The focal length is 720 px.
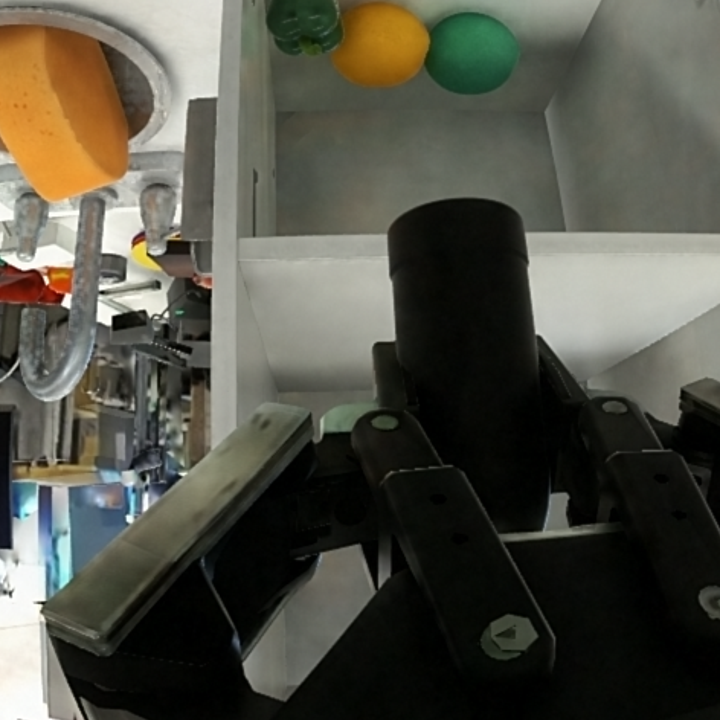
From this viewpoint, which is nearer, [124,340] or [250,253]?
[250,253]

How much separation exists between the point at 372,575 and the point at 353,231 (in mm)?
460

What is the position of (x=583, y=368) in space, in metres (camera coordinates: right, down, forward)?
(0.158, 0.007, 0.492)

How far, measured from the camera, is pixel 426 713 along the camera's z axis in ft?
0.23

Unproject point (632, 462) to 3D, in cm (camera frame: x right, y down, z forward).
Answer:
(4.1, 1.6, 10.2)

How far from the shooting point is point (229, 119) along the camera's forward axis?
26.9 cm

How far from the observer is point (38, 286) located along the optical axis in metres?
1.35

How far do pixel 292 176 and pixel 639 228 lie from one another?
0.28 metres

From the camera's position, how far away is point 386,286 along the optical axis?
294 millimetres

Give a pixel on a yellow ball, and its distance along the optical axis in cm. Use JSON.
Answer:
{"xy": [395, 57], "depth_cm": 43.3}

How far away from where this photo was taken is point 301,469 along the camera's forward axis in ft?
0.37

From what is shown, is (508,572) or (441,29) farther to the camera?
(441,29)

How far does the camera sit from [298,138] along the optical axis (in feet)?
1.89

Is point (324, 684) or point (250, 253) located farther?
point (250, 253)

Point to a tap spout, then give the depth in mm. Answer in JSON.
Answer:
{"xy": [84, 270], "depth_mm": 469}

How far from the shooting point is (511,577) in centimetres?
8.2

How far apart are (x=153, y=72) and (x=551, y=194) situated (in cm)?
34.9

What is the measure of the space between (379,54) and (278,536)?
38.7cm

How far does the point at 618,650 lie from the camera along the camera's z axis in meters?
0.08
